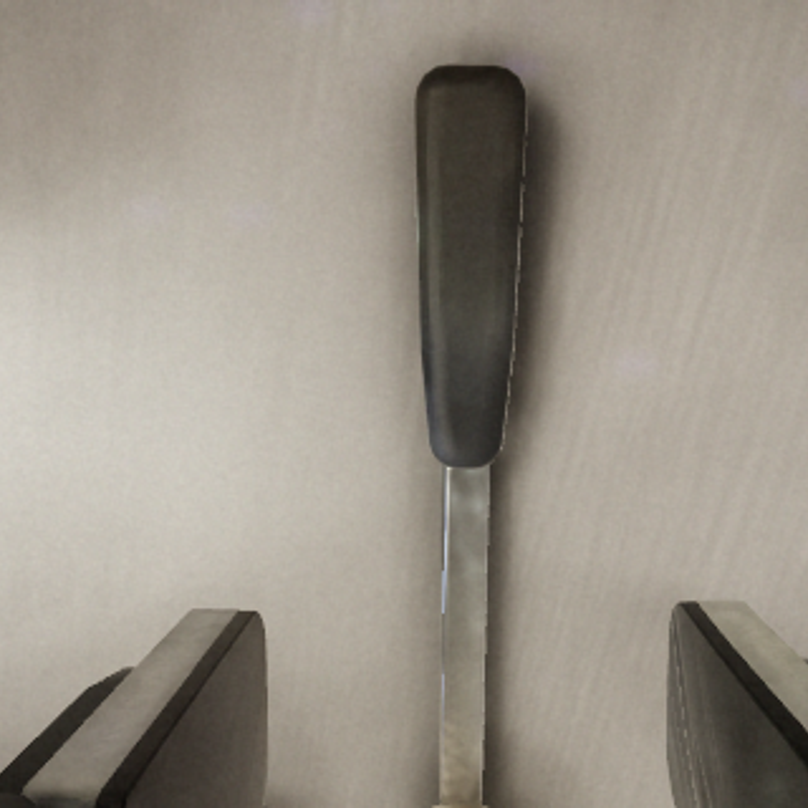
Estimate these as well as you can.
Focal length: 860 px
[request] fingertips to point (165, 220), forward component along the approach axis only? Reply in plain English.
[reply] Along where the gripper points, the separation between its tips and point (165, 220) is 3.2in.
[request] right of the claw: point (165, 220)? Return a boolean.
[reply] False
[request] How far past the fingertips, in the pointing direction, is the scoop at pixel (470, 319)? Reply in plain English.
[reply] The remaining forward travel before the fingers are even with the scoop at pixel (470, 319) is 2.8in.
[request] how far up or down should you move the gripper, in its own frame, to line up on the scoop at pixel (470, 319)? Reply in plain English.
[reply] The gripper's vertical error to the scoop at pixel (470, 319), expressed in its own frame, is 1.5in up.
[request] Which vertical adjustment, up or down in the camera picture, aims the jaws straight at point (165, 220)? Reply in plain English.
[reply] In the camera picture, the jaws need to travel toward point (165, 220) by going up.
